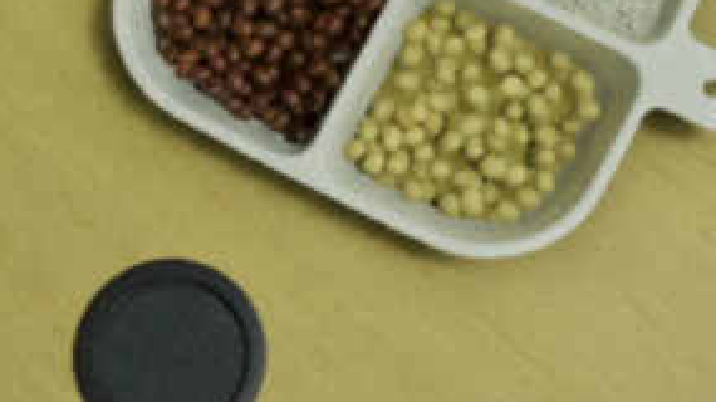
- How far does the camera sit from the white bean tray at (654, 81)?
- 45.3cm
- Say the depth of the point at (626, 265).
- 46.6cm
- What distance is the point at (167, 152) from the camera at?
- 47.1cm
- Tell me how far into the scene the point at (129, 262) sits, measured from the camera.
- 46.4cm
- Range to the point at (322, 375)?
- 45.9cm
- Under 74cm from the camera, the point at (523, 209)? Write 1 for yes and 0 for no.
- 1
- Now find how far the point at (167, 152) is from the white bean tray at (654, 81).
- 15.1cm
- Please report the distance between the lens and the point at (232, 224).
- 46.7cm
